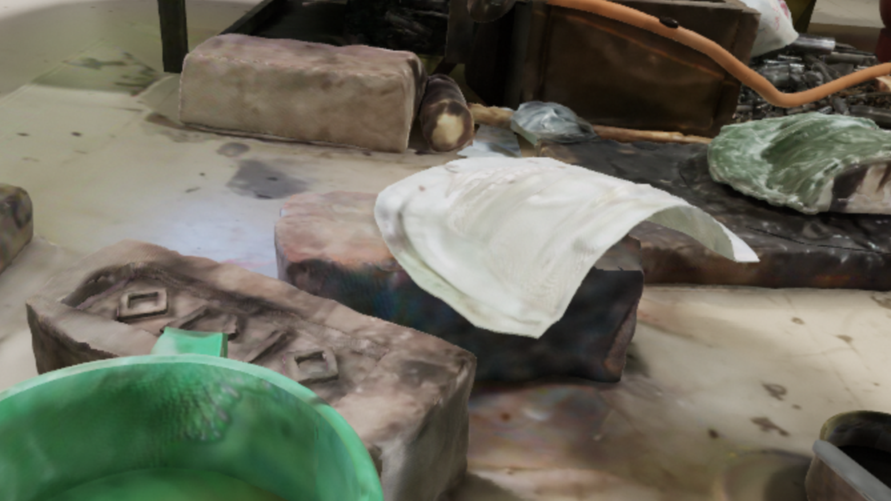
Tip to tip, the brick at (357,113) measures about two hundred fifty-eight millimetres.
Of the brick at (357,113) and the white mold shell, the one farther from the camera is the brick.
